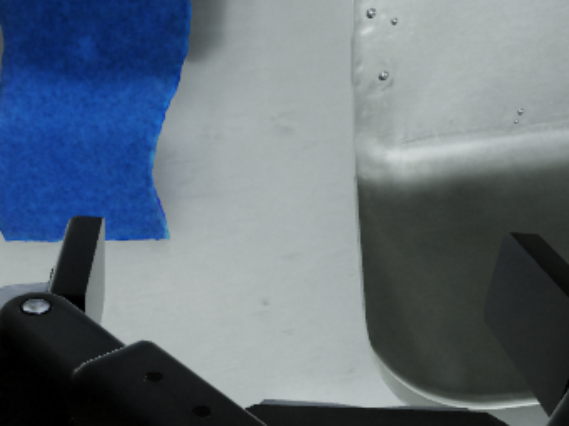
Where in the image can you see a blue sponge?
[112,12]

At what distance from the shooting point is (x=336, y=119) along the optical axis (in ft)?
1.017

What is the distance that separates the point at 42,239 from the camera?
0.944 ft

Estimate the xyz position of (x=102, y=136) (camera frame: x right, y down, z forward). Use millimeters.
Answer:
(-67, -28, 269)

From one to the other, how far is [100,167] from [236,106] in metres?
0.060

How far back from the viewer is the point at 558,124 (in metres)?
0.597

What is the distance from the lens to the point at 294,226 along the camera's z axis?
0.329 meters

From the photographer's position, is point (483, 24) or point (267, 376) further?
point (483, 24)

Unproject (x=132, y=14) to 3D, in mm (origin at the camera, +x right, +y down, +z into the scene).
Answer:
(-52, -67, 253)

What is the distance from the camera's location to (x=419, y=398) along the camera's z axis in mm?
404

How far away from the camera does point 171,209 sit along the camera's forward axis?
31.6 centimetres

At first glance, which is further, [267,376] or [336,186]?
[267,376]

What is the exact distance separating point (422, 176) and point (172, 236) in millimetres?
310

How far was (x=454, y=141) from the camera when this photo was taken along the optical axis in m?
0.590

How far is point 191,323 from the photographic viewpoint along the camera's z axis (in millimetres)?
344

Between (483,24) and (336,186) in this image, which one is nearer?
(336,186)

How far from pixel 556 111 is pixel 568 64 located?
0.033m

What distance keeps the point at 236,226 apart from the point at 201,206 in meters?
0.018
